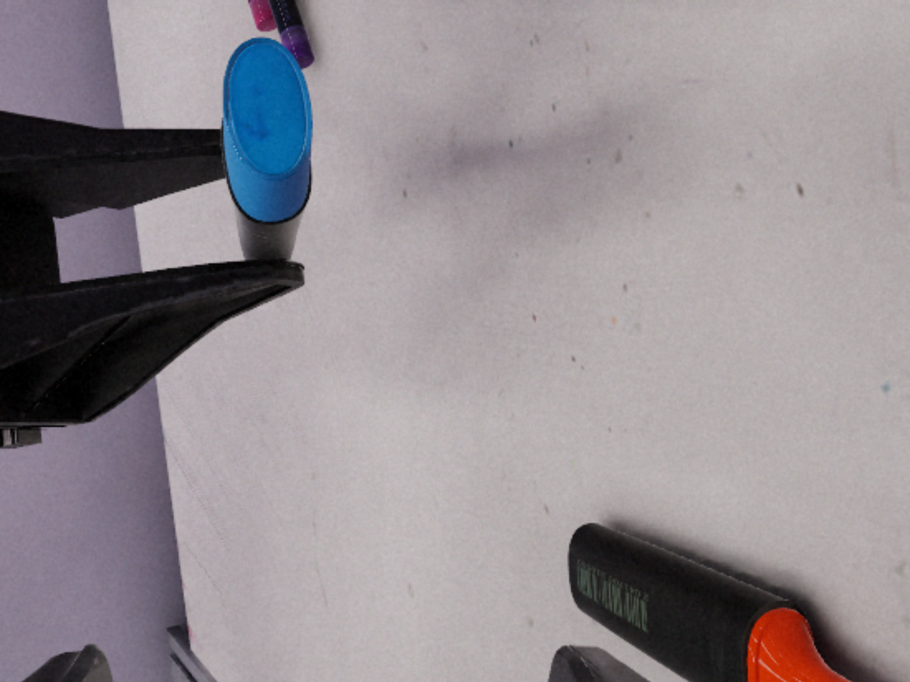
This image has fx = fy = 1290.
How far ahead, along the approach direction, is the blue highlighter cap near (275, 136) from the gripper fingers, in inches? 4.2in
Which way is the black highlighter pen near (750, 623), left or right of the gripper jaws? right
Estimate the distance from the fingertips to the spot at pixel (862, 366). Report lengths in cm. 14.6cm
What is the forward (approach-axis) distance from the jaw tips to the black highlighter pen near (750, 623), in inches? 2.8in
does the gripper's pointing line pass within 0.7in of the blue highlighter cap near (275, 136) yes
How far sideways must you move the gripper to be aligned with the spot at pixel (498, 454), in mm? 58mm to the right
